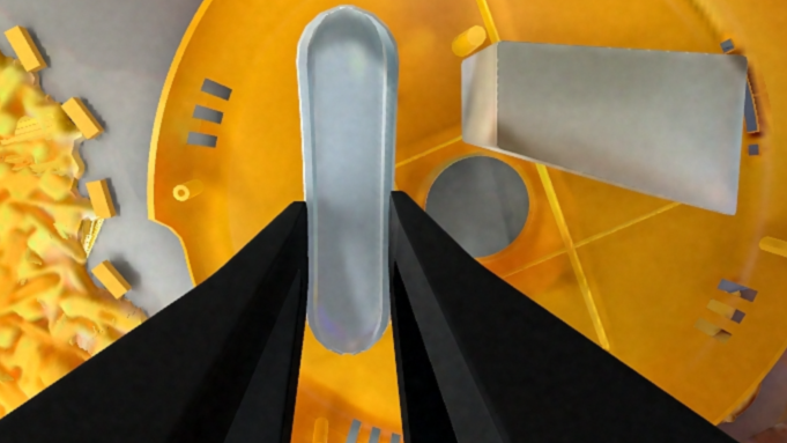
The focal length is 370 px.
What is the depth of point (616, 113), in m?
0.087
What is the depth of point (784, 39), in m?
0.103
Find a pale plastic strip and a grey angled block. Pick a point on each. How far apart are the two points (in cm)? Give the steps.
Pale plastic strip: pixel (333, 63), depth ≈ 7.4 cm
Grey angled block: pixel (658, 149), depth ≈ 8.8 cm
Offset across the image ≈ 7.7 cm
Depth offset = 8.8 − 7.4 = 1.4 cm
Distance = √(offset across the image² + depth offset²) = √(7.7² + 1.4²) = 7.8 cm
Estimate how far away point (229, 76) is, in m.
0.110
